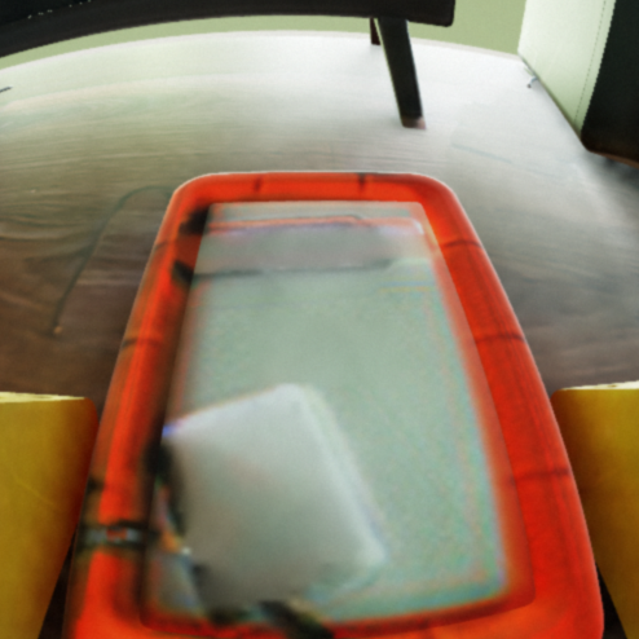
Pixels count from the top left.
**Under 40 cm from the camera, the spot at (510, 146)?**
Yes.

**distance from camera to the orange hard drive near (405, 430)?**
Around 6.6 cm.

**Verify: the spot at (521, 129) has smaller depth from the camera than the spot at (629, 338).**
No.

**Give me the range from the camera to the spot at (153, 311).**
Around 7.6 cm.

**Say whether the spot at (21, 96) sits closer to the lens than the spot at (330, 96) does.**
No.

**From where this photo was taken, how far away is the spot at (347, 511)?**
Around 5.7 cm.

